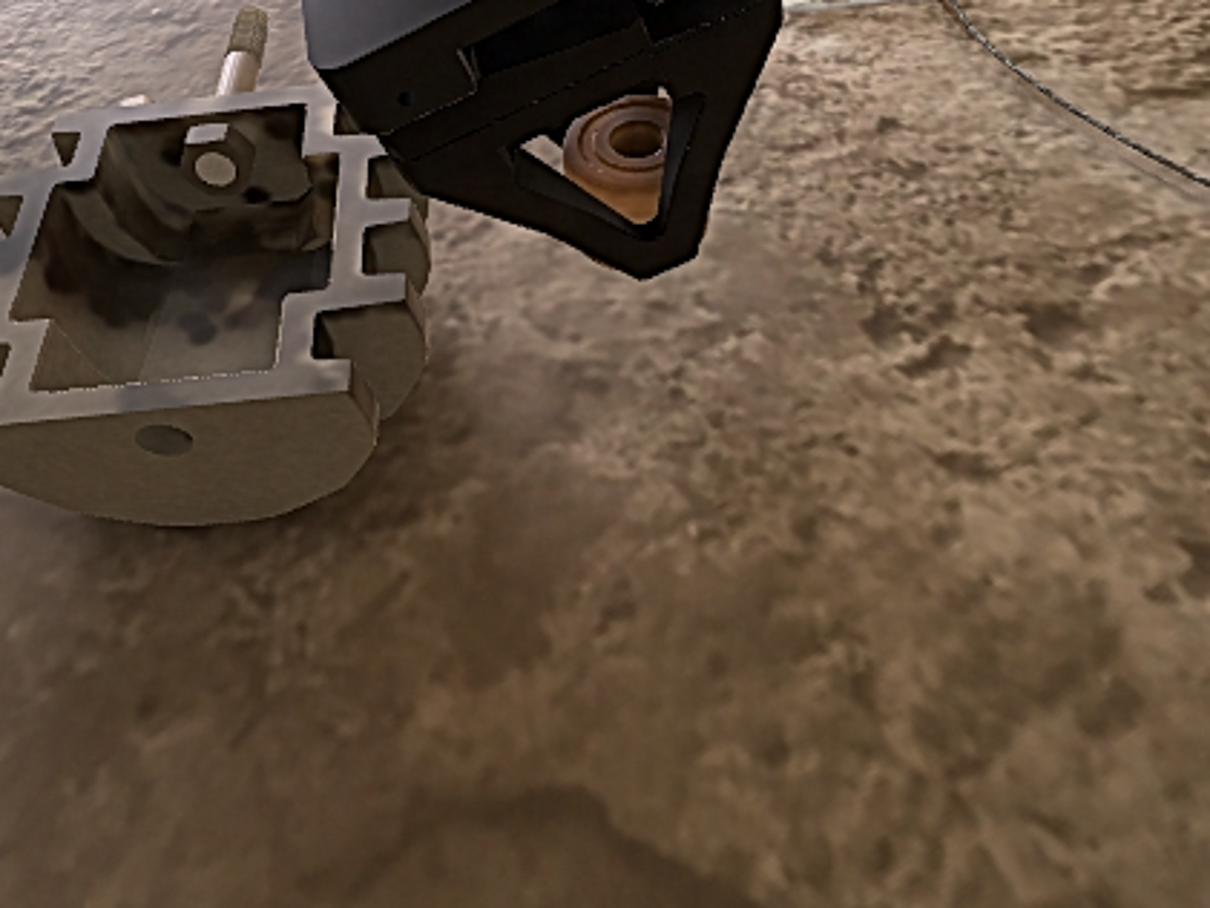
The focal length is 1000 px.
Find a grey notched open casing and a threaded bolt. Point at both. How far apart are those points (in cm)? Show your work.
Grey notched open casing: at (306, 277), depth ≈ 25.5 cm
Threaded bolt: at (239, 56), depth ≈ 27.5 cm
Difference in the image plane ≈ 6.7 cm
Depth difference = 27.5 - 25.5 = 2.0 cm
Straight-line distance = √(difference in the image plane² + depth difference²) = √(6.7² + 2.0²) = 7.0 cm
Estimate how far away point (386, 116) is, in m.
0.142
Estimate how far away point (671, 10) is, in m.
0.160
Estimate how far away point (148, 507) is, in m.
0.224
